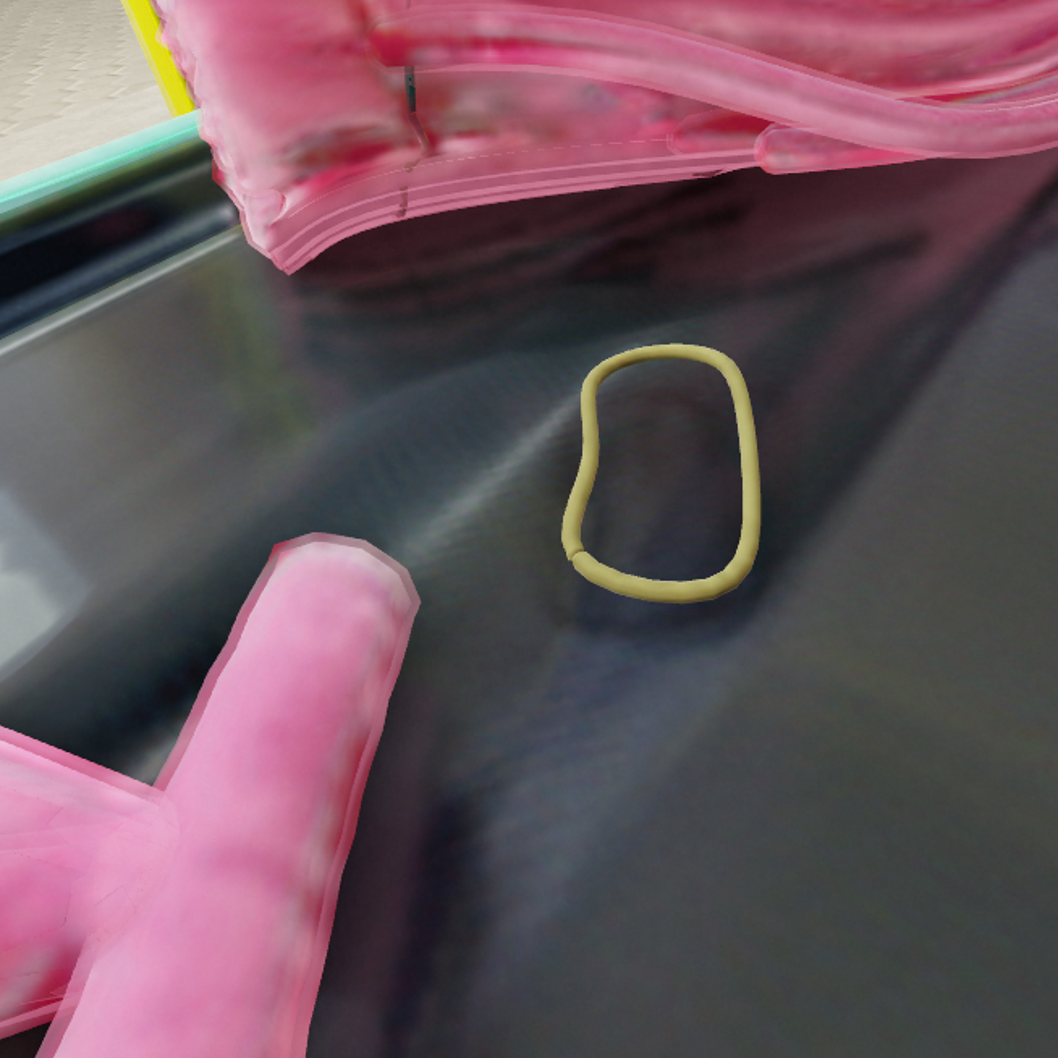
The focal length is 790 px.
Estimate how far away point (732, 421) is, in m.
0.09
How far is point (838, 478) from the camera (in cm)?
7.7
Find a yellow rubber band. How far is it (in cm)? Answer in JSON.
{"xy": [746, 424], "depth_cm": 8.0}
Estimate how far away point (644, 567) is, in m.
0.07
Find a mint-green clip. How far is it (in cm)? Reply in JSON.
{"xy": [42, 178], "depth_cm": 15.5}
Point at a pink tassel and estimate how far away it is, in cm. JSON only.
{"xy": [93, 898], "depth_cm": 4.1}
